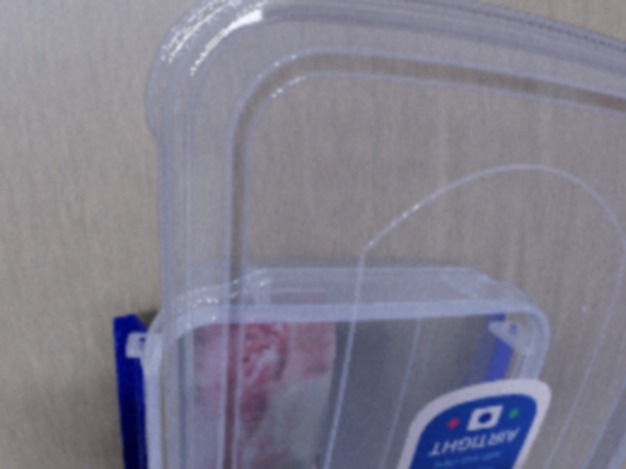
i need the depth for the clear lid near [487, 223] 0.091 m
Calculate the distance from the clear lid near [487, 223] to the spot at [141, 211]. 0.131 m
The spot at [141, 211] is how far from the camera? 0.178 m
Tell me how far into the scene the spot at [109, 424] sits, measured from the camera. 0.202 m
